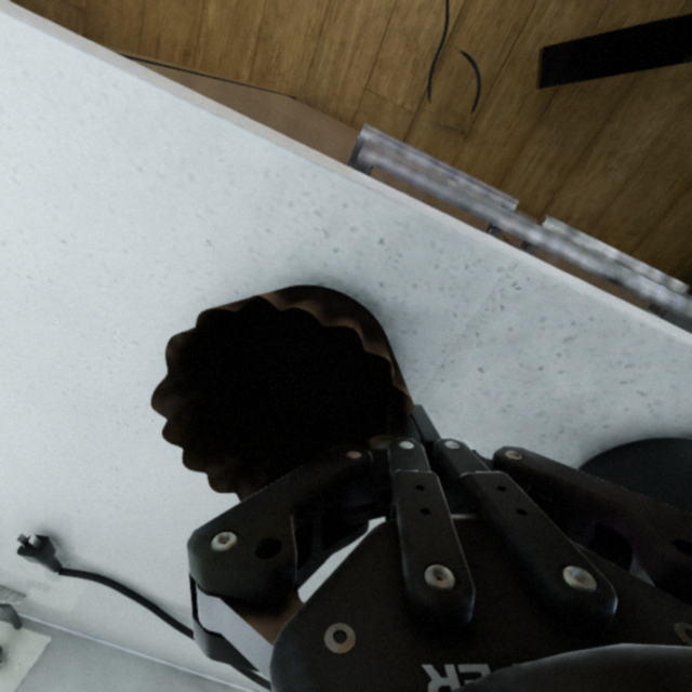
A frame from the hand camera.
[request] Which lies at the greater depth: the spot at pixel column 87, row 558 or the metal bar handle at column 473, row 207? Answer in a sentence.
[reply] It's the spot at pixel column 87, row 558.
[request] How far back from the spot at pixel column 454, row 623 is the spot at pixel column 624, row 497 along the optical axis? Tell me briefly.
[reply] By about 0.036 m.
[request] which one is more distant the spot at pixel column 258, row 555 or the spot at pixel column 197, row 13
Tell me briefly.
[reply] Probably the spot at pixel column 197, row 13.
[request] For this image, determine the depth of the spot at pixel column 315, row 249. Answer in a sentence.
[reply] The camera is 0.190 m from the spot at pixel column 315, row 249.
